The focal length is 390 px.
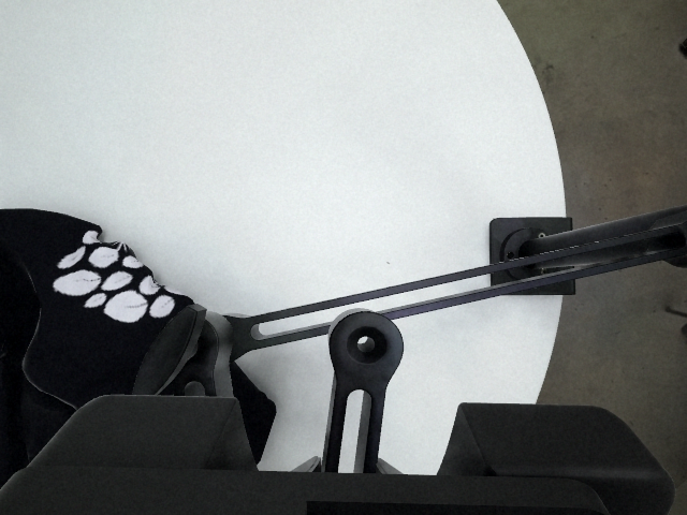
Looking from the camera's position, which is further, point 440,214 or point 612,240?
point 440,214

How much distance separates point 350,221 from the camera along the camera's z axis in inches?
15.21

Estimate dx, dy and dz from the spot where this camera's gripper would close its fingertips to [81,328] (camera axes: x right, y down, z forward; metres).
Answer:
(-0.202, -0.024, 0.154)

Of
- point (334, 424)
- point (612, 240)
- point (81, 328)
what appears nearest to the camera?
point (334, 424)

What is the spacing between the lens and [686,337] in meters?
1.111

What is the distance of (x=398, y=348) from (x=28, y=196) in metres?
0.408

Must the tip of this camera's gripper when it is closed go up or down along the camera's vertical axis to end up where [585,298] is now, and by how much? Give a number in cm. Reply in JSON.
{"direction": "down", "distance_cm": 3.8}

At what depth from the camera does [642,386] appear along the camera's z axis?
109.4cm

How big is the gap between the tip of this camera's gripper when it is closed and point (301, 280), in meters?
0.242

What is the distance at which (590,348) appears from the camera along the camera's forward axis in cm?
109.8

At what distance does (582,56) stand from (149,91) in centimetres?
127.4

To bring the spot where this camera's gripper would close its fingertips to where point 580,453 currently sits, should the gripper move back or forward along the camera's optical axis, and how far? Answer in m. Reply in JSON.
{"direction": "back", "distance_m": 0.106}

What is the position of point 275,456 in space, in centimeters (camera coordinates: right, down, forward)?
(-6.3, 18.5, 36.6)

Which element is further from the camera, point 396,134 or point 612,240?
point 396,134

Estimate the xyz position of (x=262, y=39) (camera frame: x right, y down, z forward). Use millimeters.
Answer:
(-82, -221, 397)

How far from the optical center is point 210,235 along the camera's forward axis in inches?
14.93

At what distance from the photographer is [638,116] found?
116.3 cm

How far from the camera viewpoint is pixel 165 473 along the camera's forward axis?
0.126 ft

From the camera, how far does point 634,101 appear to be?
116.7cm

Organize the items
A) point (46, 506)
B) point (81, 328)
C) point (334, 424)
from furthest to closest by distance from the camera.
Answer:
1. point (81, 328)
2. point (334, 424)
3. point (46, 506)

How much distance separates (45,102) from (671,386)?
58.72 inches

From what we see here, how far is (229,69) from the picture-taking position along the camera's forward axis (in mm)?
393

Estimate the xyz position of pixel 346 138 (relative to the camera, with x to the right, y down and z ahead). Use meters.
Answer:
(0.003, -0.119, 0.393)

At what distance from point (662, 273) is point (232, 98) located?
1276 mm

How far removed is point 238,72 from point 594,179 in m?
1.119

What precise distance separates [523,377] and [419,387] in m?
0.103

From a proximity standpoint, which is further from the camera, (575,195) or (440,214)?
(575,195)
